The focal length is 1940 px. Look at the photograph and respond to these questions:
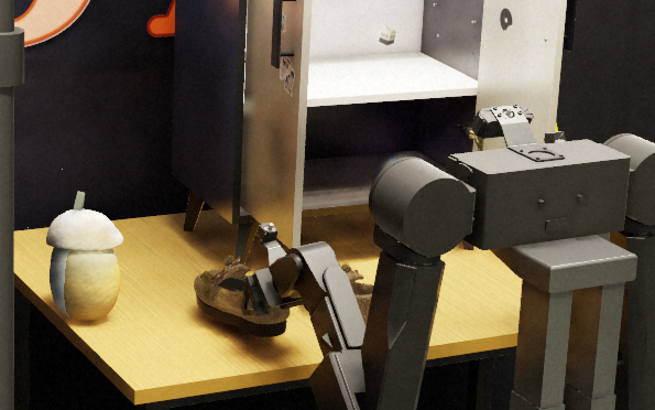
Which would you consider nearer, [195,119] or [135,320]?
[135,320]

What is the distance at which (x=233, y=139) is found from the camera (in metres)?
3.441

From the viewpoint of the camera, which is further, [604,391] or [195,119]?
[195,119]

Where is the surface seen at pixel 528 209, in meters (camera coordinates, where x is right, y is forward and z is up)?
(0.296, 2.851, -0.007)

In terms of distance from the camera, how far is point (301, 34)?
3.177 meters

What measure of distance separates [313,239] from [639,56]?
101.6cm

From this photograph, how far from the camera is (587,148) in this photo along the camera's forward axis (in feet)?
9.697

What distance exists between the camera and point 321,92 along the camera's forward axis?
3551 mm

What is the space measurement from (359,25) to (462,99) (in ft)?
0.844

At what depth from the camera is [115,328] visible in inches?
128.51

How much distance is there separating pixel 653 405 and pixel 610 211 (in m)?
0.372

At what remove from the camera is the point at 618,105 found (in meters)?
4.402

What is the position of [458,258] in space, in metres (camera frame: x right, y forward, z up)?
(0.250, 3.701, -0.102)

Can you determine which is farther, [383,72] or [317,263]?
[383,72]

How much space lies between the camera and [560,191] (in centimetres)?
287.0

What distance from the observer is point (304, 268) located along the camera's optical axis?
10.006ft

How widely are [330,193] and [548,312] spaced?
906mm
